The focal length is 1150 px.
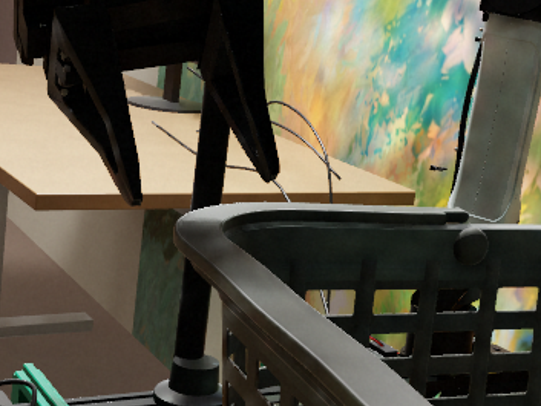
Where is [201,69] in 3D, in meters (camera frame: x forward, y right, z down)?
(0.531, -0.032, -0.061)

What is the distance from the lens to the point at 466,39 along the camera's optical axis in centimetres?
201.2

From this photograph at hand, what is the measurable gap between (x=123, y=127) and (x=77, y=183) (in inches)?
56.88

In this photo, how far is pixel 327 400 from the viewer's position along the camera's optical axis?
384 mm

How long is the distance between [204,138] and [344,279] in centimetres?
40.5

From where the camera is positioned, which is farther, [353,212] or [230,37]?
[353,212]

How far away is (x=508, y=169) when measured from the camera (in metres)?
0.999

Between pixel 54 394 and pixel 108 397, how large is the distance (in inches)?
2.28

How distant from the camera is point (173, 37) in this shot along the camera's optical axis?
51.4 centimetres

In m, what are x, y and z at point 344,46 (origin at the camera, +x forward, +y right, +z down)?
(2.378, 0.153, -0.325)

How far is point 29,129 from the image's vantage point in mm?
2298

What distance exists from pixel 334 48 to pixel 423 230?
187.9 cm

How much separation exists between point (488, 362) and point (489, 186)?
0.432 m

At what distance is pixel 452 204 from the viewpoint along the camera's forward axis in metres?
1.022

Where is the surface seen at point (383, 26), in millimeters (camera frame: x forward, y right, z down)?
(2246, 223, -347)

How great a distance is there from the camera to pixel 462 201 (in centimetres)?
101.8

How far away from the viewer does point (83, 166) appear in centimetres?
201.4

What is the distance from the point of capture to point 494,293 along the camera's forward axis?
0.585 m

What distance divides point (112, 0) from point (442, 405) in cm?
26.9
